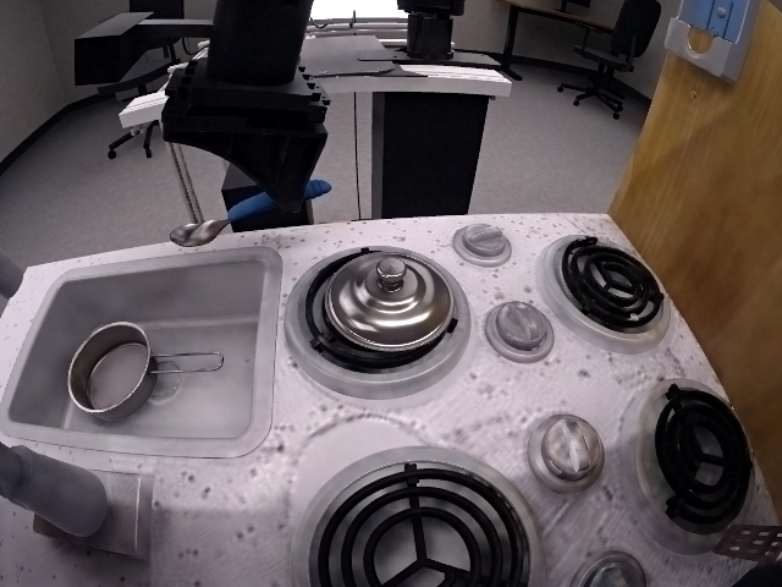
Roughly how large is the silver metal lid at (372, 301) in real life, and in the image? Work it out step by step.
Real size ≈ 8.7 cm
Opposite edges: (325, 301), (454, 301)
Size in the image = 454 − 325 = 129 px
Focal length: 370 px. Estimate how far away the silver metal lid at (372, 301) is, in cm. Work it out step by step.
Distance = focal length × real size ÷ size in the image = 370 × 8.7 ÷ 129 = 25.0 cm
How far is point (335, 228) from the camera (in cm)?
33.4
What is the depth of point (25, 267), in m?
1.142
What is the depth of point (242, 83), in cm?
17.3
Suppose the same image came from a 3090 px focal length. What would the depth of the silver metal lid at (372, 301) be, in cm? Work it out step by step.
Distance = focal length × real size ÷ size in the image = 3090 × 8.7 ÷ 129 = 208.4 cm
